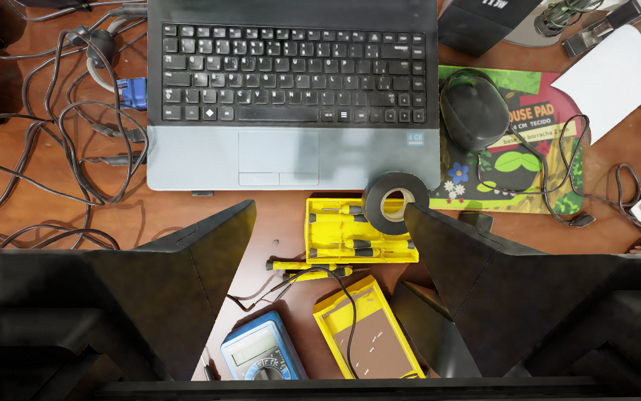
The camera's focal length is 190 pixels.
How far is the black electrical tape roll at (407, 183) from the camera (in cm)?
20.4
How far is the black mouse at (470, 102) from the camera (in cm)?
24.5
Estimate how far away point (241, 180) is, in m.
0.22
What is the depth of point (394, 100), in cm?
22.8
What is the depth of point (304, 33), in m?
0.23
